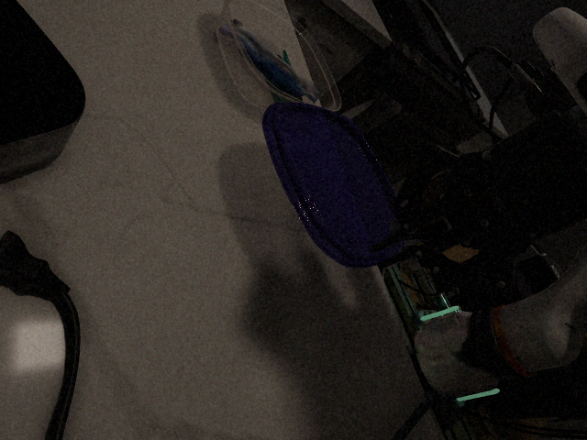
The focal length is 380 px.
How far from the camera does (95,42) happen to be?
0.33 meters

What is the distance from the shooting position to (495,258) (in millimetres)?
796

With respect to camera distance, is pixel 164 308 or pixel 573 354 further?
pixel 573 354

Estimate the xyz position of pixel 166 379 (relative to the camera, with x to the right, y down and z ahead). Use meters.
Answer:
(-0.080, 0.101, 0.242)

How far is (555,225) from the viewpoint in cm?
25.0

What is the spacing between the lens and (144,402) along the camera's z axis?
227mm

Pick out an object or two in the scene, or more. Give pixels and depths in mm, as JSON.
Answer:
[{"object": "dark blue cable", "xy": [399, 433], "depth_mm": 309}, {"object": "black power cord", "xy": [15, 255], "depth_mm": 201}, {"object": "purple lid", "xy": [319, 152], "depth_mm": 370}]

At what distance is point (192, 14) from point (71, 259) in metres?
0.35

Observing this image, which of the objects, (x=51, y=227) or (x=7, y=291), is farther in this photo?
(x=51, y=227)

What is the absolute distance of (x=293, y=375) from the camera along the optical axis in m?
0.31

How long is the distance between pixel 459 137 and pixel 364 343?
4.949 ft

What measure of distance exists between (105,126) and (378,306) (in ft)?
1.09

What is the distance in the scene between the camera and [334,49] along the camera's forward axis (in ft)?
3.66

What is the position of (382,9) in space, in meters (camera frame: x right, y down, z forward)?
(0.292, -0.687, 1.247)

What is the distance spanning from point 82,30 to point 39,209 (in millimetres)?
182

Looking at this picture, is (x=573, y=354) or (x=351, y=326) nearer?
(x=351, y=326)

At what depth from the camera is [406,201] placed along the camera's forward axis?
318 millimetres

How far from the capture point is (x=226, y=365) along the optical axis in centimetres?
27.5
